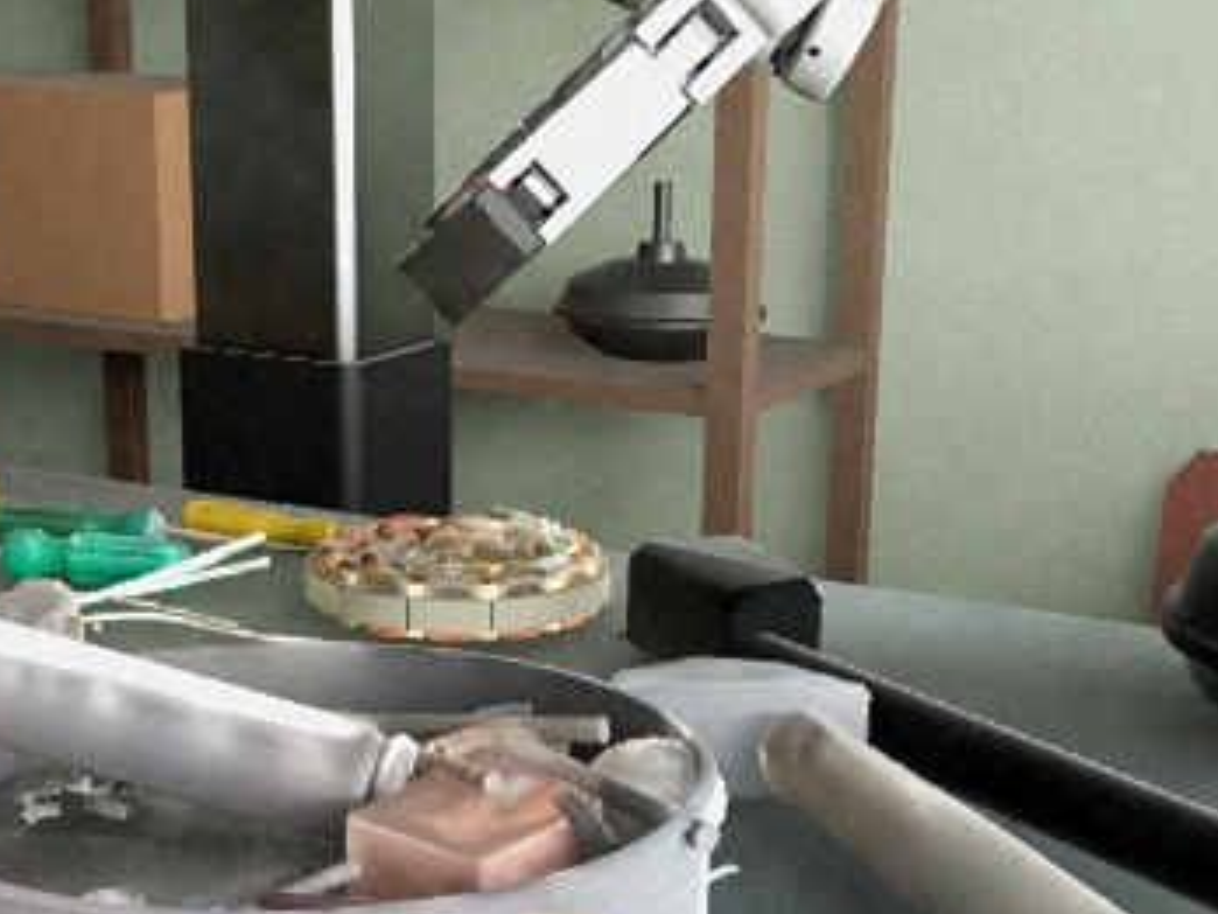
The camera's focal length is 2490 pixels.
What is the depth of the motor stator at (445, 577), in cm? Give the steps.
True size ≈ 13.1 cm
Edge pixels: (304, 586), (608, 568)
Size in pixels = √((608 − 304)² + (586 − 568)²) = 305 px
Depth = focal length × true size / size in pixels = 2490 × 13.1 / 305 = 106.9 cm
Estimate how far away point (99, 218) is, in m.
2.69
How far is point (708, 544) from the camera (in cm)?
102.1
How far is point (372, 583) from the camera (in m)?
1.04
